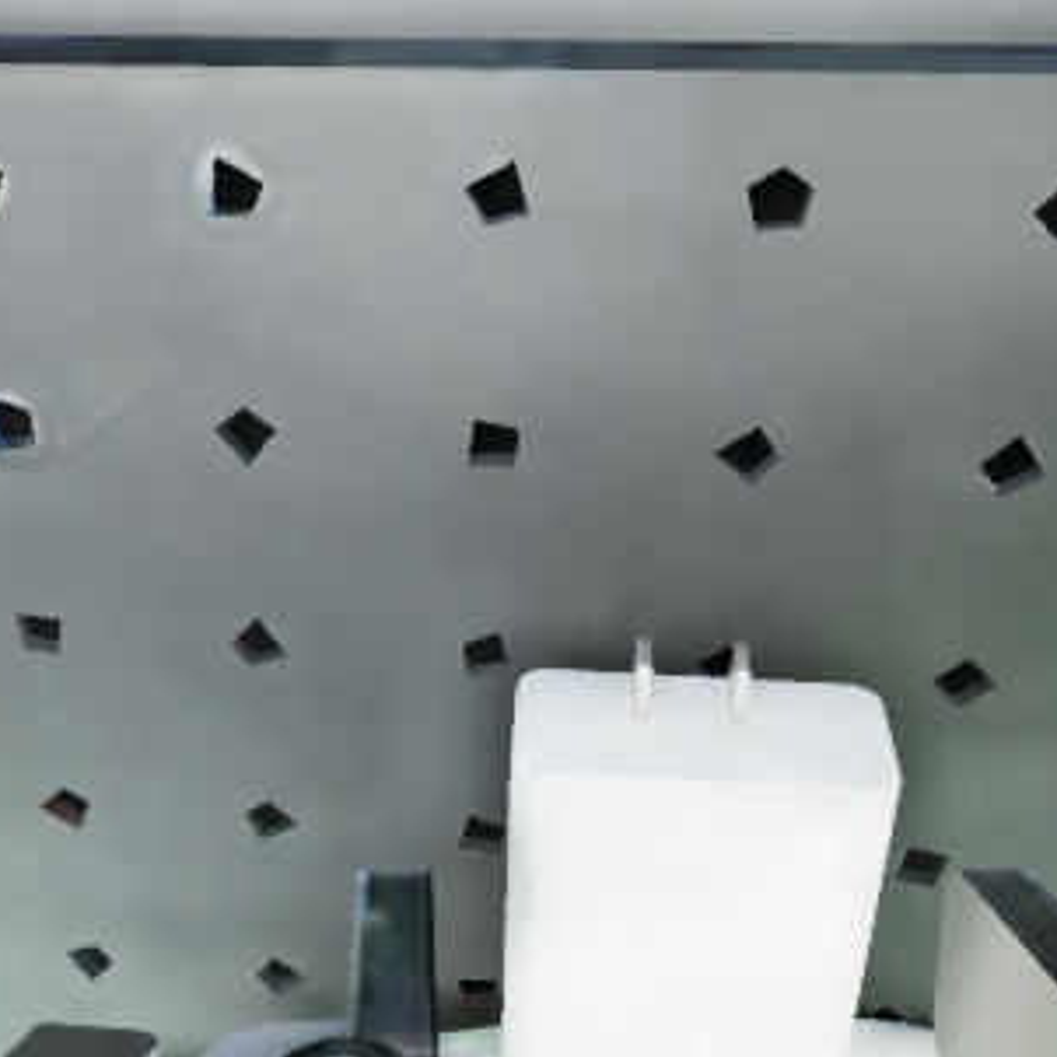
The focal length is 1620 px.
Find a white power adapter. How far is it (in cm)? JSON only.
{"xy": [673, 967], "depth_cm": 17.3}
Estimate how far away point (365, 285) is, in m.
0.157
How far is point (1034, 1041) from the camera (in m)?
0.139
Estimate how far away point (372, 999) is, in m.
0.134
